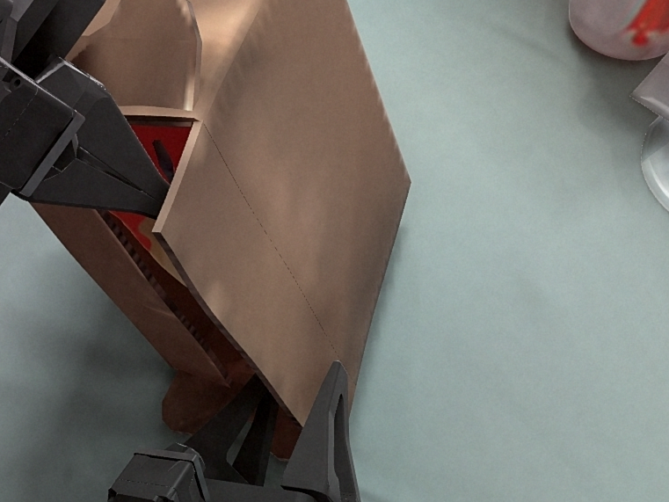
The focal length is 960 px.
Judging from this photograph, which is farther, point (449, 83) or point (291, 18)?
point (449, 83)

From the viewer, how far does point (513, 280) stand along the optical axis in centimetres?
59.4

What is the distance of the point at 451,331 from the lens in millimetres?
577

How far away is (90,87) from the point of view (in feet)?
1.024

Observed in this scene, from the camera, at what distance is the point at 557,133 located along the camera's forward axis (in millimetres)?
651

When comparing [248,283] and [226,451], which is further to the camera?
[226,451]

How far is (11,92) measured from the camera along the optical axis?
0.233 metres

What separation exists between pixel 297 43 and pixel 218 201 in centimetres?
9.7

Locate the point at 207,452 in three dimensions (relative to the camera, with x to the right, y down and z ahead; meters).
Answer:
(-0.055, 0.088, 0.428)

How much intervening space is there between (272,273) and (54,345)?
0.709 ft

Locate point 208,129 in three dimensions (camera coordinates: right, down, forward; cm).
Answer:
(-4.7, -4.5, 36.3)

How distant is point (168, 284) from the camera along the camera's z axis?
0.548 m

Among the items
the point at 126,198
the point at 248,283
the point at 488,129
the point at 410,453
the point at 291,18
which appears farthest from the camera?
the point at 488,129

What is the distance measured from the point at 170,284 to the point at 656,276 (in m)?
0.298

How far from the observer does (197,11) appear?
40.1 cm

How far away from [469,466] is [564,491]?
0.179 ft

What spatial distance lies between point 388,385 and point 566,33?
30.8 centimetres

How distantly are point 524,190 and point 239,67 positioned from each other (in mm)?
296

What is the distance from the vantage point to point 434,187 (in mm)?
630

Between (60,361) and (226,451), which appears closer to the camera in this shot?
(226,451)

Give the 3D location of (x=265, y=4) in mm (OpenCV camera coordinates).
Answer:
(-29, -102, 398)

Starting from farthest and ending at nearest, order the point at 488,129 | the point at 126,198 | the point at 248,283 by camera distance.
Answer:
the point at 488,129 → the point at 248,283 → the point at 126,198

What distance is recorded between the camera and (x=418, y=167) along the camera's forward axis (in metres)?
0.638
